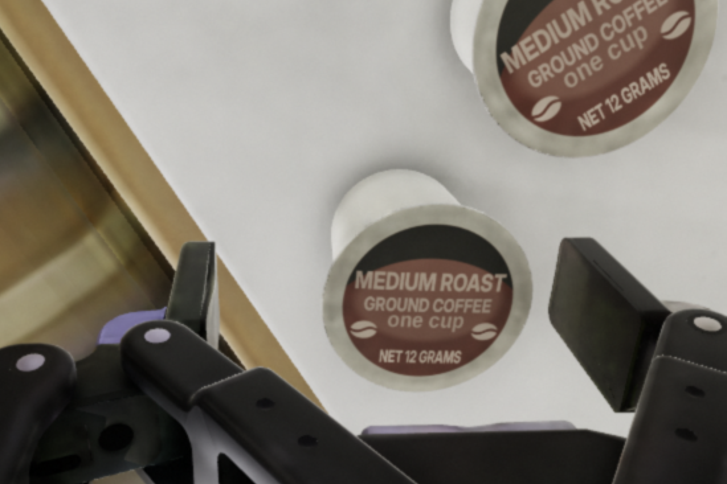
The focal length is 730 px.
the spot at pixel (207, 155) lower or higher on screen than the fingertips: Higher.
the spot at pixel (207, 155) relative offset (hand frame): Left 1.6 in, up 0.5 in, forward 1.6 in.
